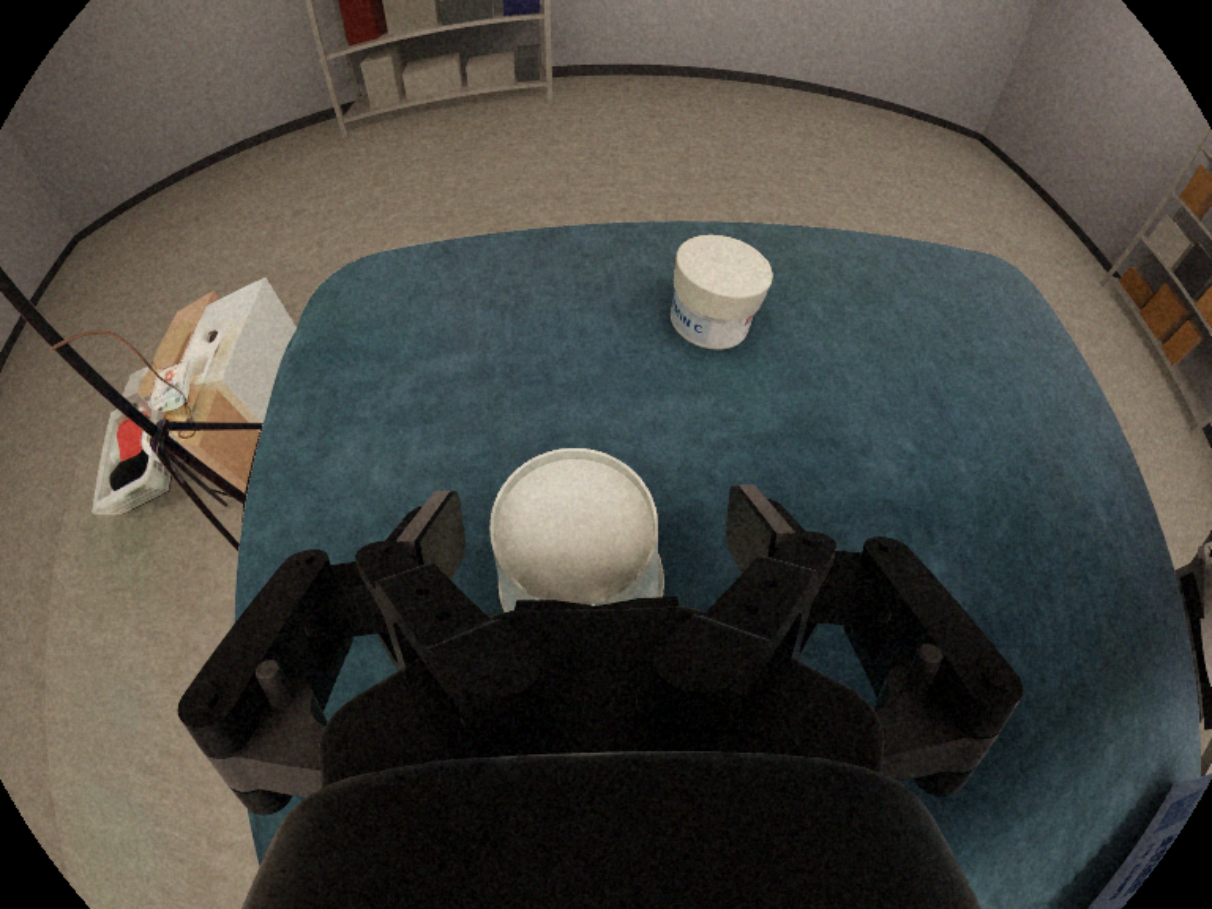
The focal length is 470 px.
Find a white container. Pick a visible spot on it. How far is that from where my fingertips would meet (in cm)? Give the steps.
Where the fingertips would meet: at (594, 509), depth: about 15.3 cm
White container: at (693, 325), depth: about 25.8 cm
Ahead = object depth - fingertip depth = 25.8 - 15.3 = 10.5 cm
Right of the fingertips: about 5.3 cm
Down from the fingertips: about -9.1 cm
Distance = sqrt(ahead^2 + right^2 + down^2) = sqrt(10.5^2 + 5.3^2 + (-9.1)^2) = 14.9 cm
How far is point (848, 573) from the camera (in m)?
0.097
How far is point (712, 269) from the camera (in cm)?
23.5
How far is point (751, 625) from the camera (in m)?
0.067
